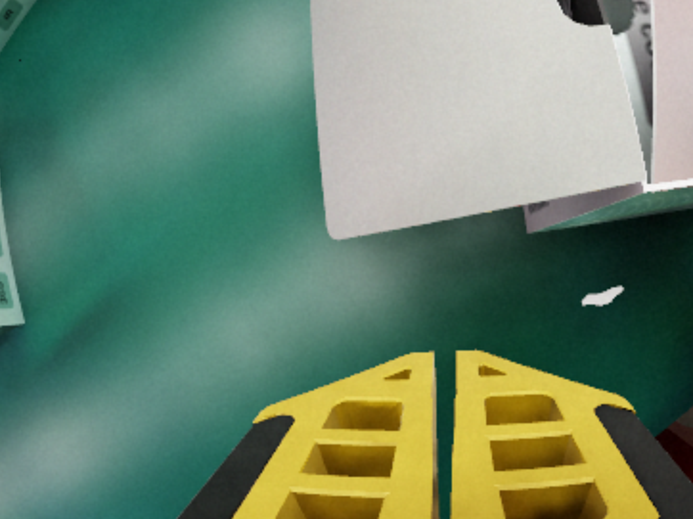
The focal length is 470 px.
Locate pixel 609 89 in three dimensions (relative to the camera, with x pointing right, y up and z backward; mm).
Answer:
(48, 31, -74)

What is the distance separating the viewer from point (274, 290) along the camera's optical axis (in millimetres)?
183

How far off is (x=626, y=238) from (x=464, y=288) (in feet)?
0.224

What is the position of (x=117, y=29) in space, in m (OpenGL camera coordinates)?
(-0.119, 0.108, -0.200)

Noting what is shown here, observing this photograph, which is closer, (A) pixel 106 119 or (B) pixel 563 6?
(B) pixel 563 6

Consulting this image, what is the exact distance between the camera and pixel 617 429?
5.1 cm

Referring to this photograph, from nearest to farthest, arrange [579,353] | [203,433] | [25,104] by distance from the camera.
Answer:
[579,353]
[203,433]
[25,104]

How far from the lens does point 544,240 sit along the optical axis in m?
0.167

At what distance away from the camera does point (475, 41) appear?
3.69 inches

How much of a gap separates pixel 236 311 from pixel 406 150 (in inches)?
4.17

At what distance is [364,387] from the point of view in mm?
75

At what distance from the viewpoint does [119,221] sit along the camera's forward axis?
0.195 m

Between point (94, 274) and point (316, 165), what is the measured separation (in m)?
0.114

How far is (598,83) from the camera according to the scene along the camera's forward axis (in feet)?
0.246

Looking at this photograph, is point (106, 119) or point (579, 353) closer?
point (579, 353)

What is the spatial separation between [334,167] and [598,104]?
0.073 metres

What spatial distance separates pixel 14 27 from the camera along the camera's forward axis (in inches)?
8.34
